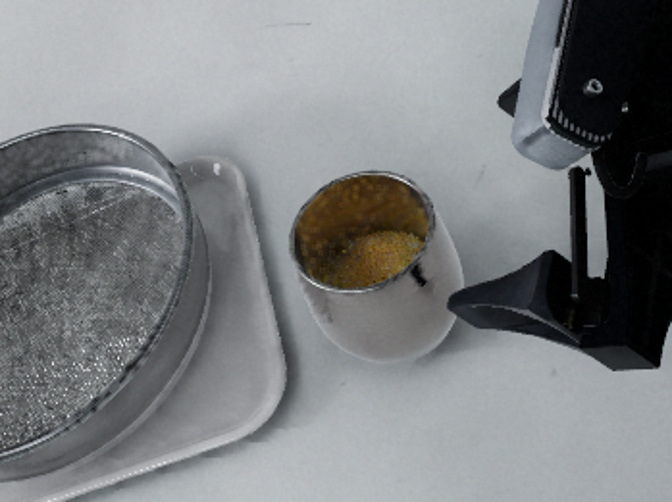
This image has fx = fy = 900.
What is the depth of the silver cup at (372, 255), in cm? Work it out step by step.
Real size: about 9.0 cm
Endpoints: (338, 178), (417, 357)
Apparent size = sqrt((417 - 338)^2 + (357 - 178)^2) = 196 px
Distance from the camera = focal length * real size / apparent size = 900 * 9.0 / 196 = 41.3 cm
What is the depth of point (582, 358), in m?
0.41
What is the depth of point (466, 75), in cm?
54.8
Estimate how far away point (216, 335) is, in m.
0.48
